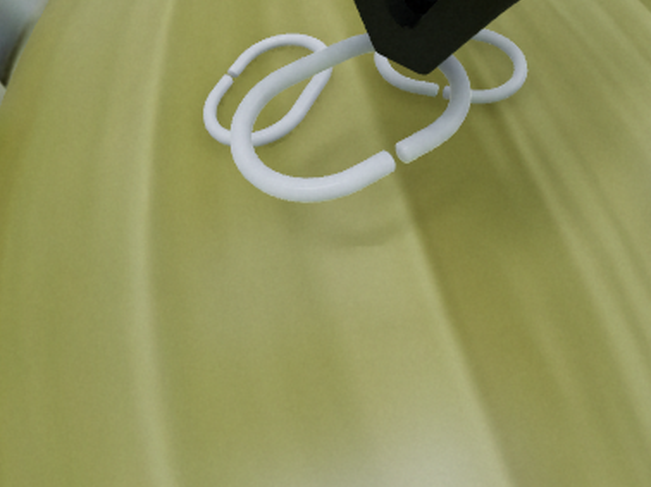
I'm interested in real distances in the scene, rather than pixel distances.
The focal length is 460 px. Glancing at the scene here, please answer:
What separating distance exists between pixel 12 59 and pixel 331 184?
23.1 centimetres

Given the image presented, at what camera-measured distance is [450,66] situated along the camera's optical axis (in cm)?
9.4

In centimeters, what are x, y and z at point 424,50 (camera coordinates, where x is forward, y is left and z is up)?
(8.9, -2.0, 4.1)

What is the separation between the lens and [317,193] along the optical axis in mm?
85

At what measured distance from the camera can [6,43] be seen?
0.195m

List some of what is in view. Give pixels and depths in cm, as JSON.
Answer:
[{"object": "white plastic ring", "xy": [243, 143], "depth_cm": 9.2}]

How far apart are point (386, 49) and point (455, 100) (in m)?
0.021

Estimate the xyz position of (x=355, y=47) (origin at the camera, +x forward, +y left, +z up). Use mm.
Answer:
(102, -6, 46)

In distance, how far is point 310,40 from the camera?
15.9 cm

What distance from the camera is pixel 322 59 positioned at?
10.1 cm

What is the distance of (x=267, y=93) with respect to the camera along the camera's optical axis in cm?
9.9

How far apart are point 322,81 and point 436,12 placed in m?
0.077

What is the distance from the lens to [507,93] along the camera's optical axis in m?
0.134

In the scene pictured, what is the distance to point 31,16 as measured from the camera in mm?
218
